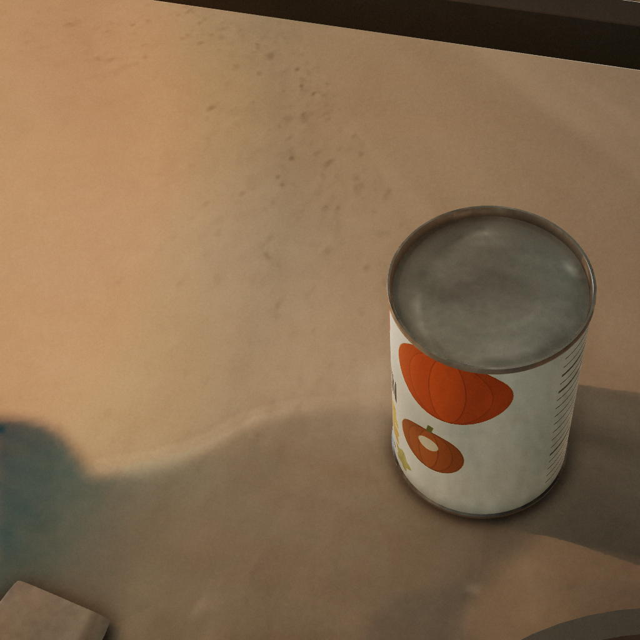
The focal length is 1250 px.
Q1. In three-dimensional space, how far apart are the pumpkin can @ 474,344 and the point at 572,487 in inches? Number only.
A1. 4.6

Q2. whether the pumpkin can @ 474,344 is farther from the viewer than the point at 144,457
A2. nope

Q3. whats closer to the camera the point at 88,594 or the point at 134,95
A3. point at 88,594

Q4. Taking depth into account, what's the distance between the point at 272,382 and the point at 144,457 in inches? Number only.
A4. 2.6

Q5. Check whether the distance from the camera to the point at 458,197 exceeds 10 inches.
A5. yep

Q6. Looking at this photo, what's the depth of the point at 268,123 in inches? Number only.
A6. 26.2

